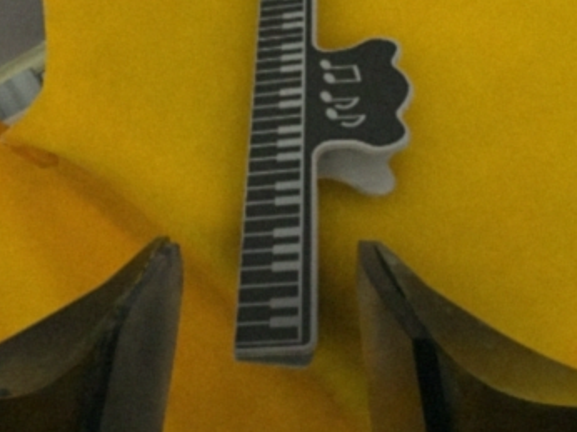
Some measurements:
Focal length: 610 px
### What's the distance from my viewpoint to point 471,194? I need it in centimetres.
approximately 18.0cm

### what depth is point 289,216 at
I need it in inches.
approximately 5.9in

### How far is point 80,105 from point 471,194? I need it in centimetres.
approximately 11.6cm

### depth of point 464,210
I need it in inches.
approximately 7.0in

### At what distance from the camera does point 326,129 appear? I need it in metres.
approximately 0.163m

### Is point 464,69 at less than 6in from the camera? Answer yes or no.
no

